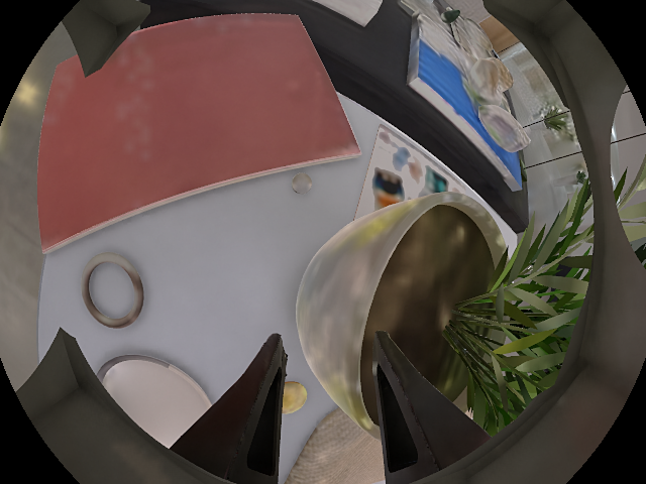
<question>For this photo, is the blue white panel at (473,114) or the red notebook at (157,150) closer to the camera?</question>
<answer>red notebook</answer>
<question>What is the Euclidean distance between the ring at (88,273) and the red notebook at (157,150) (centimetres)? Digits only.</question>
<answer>13.7</answer>
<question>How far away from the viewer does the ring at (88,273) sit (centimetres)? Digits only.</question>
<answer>14.2</answer>
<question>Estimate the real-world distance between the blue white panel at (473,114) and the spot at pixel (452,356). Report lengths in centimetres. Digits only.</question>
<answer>54.8</answer>
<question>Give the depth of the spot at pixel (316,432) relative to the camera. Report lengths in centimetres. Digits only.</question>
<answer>22.6</answer>
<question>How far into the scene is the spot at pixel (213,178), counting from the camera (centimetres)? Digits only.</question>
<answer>19.7</answer>
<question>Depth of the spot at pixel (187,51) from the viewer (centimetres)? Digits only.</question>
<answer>18.1</answer>
